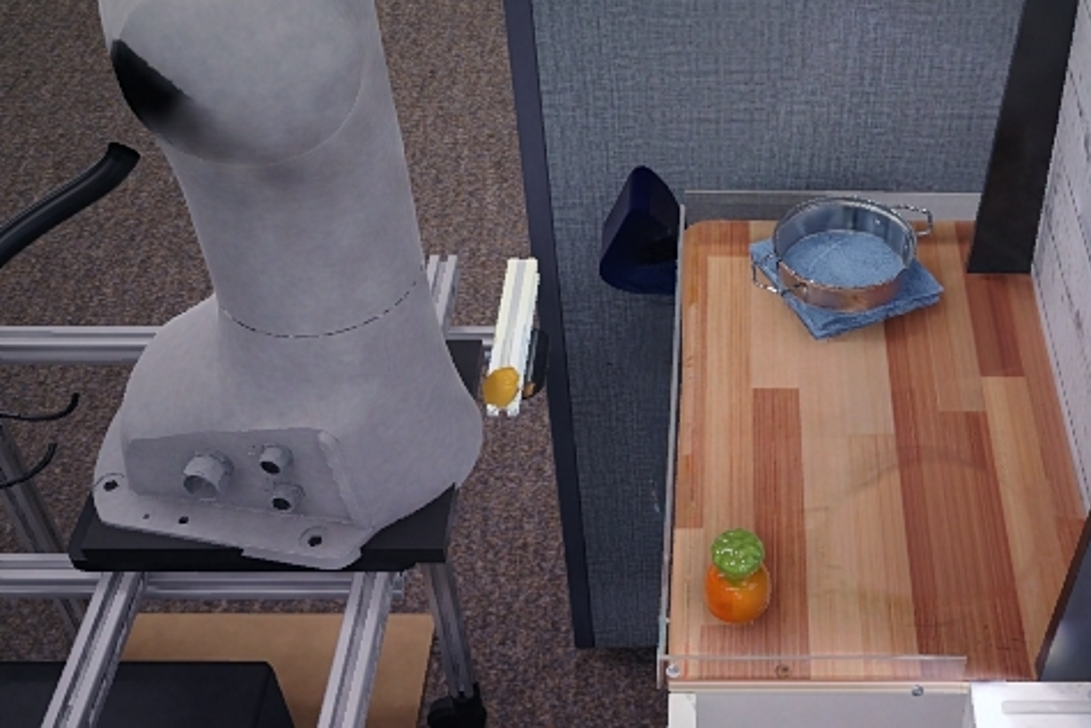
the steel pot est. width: 0.098 meters
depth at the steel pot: 1.030 meters
